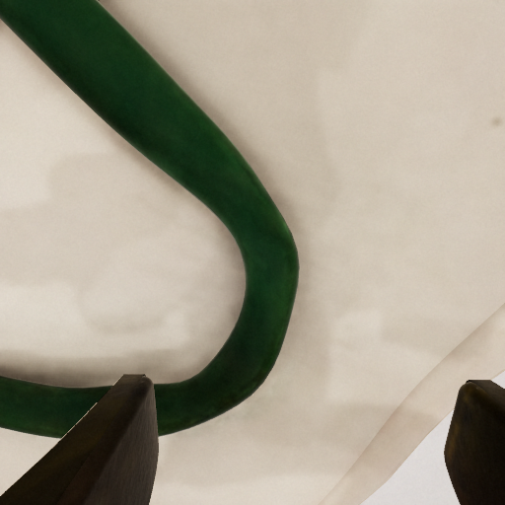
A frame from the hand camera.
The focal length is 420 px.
What lateral offset do the fingertips have to make up to be aligned with the spot at pixel (465, 273)?

47 millimetres to the right

How far is the spot at pixel (36, 273) from the fingertips, broken down into sideways, up-down and forward-back?

73 millimetres to the left, 15 millimetres up, 43 millimetres forward

If the gripper moves 50 millimetres in the direction it points, is it still short of the spot at pixel (465, 273), or not?

no

Does the hand's line of travel pass the spot at pixel (54, 377) at a distance of 40 millimetres or less?

no

What's the depth to the spot at pixel (54, 377)?

roughly 134 millimetres

